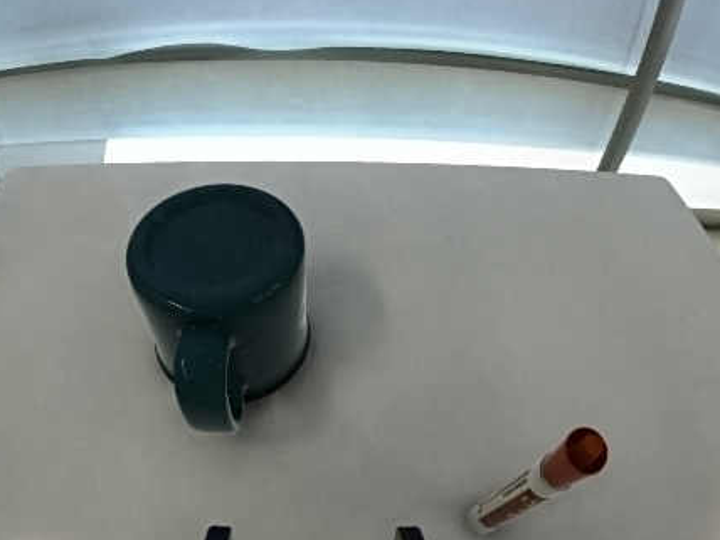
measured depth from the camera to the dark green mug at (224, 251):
0.226 m
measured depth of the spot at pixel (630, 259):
0.380 m
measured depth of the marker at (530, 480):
0.169 m
